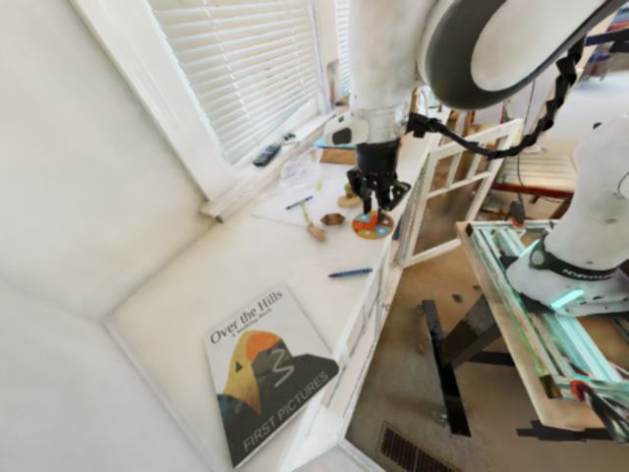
[request] ok so the clear plastic bag located at (299, 168) and the book located at (277, 380), which one is further away from the camera in this shot
[reply] The clear plastic bag is farther.
[request] Of the spot at pixel (419, 198) and the spot at pixel (228, 417), which has the smaller depth?
[reply] The nearer one is the spot at pixel (228, 417).
[request] Now determine: the spot at pixel (417, 292) or the spot at pixel (580, 249), which is farther from the camera?
[reply] The spot at pixel (417, 292) is further.
